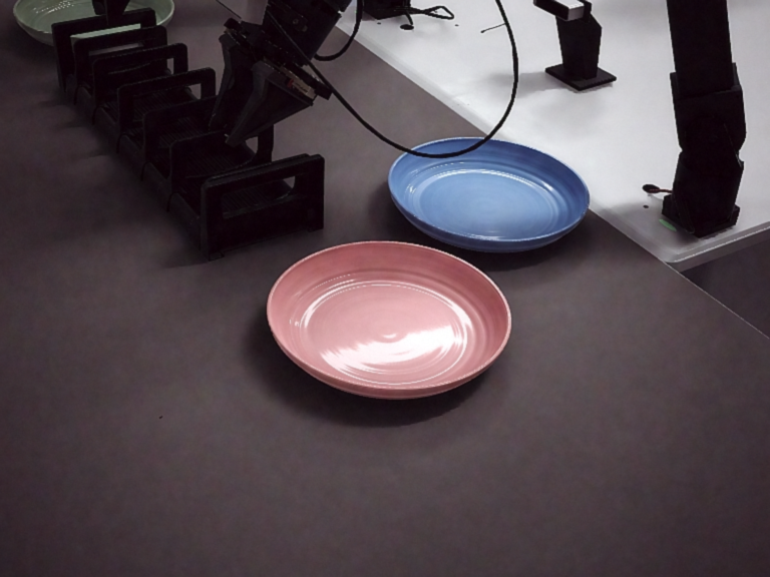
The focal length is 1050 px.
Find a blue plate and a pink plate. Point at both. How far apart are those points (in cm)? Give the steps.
Blue plate: pixel (489, 177), depth ~ 108.5 cm
Pink plate: pixel (381, 317), depth ~ 88.3 cm
Difference across the image ~ 17.8 cm
Depth difference = 108.5 - 88.3 = 20.2 cm
Total distance = sqrt(difference across the image**2 + depth difference**2) = sqrt(17.8**2 + 20.2**2) = 26.9 cm
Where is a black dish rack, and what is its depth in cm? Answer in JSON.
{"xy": [151, 134], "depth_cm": 102.2}
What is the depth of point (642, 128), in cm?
119.9
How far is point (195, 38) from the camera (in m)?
1.341
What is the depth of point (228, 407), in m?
0.791
